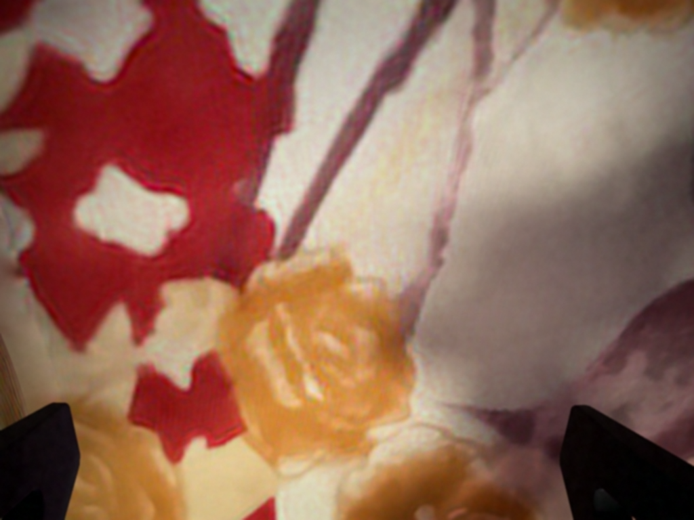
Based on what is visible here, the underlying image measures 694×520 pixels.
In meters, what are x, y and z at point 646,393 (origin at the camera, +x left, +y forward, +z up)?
(-0.167, 0.350, -0.074)

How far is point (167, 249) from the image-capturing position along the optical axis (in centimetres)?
29.2

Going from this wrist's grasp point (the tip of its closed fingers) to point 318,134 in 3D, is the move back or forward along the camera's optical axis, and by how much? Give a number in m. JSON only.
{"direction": "forward", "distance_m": 0.150}

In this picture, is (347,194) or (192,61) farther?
(347,194)

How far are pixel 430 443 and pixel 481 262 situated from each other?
12.3 centimetres

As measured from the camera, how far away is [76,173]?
268mm

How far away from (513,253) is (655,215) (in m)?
0.064

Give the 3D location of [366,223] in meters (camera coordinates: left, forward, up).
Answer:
(-0.009, 0.295, 0.017)

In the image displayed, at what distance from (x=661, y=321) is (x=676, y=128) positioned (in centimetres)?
10.7

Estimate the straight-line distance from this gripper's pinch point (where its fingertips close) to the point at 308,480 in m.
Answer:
0.276

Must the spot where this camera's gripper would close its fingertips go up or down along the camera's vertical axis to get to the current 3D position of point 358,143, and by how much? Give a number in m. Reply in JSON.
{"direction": "up", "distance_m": 0.081}

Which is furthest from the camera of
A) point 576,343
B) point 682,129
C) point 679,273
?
point 576,343

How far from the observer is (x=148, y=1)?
0.234 m

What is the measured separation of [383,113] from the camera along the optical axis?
260 mm

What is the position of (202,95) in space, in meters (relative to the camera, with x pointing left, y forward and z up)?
(0.058, 0.254, 0.066)

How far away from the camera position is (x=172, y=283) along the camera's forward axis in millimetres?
301

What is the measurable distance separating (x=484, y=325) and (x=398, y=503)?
13.2cm

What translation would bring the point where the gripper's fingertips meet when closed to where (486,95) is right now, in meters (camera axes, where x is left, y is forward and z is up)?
(-0.060, 0.138, 0.097)

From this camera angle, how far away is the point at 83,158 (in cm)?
26.5

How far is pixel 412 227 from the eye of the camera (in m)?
0.294

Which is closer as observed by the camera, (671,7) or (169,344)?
(671,7)

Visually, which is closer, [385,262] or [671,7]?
[671,7]

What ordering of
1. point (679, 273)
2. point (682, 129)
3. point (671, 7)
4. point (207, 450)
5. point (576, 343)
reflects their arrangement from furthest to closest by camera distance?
point (207, 450) → point (576, 343) → point (679, 273) → point (682, 129) → point (671, 7)

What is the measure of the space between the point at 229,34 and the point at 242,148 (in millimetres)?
48

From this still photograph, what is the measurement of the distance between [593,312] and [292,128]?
0.575 ft

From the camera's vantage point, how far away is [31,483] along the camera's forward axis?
0.317 ft

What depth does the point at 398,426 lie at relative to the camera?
360mm
